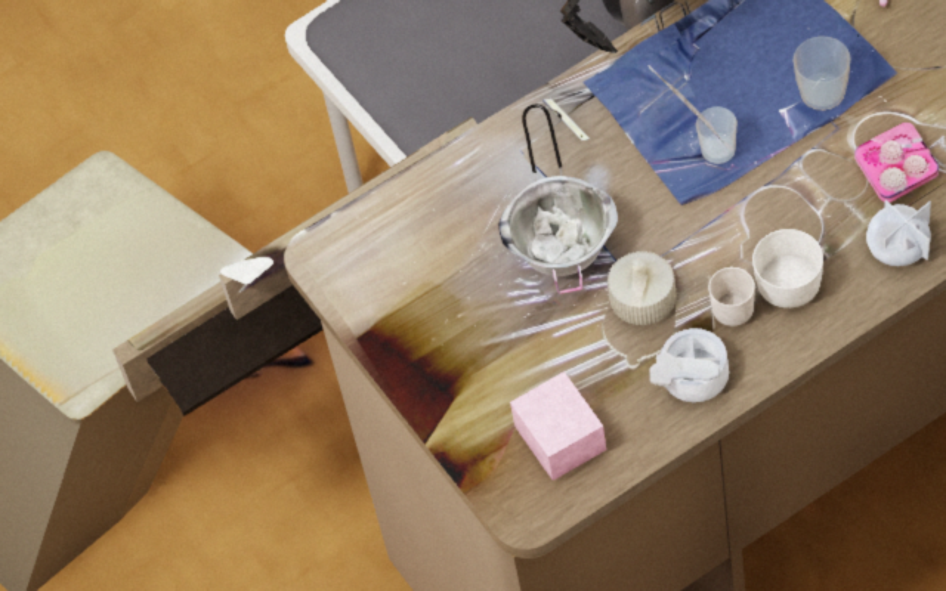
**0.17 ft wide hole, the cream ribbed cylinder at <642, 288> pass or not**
no

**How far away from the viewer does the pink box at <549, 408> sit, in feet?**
about 13.0 ft

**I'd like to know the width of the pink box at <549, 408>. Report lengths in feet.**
about 0.3 ft

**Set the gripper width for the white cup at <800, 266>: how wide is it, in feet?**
about 0.3 ft

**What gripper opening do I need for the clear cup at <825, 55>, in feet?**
about 0.2 ft

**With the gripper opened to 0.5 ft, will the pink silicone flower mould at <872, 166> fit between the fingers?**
yes

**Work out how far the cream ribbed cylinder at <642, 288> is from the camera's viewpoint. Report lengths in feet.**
about 13.3 ft

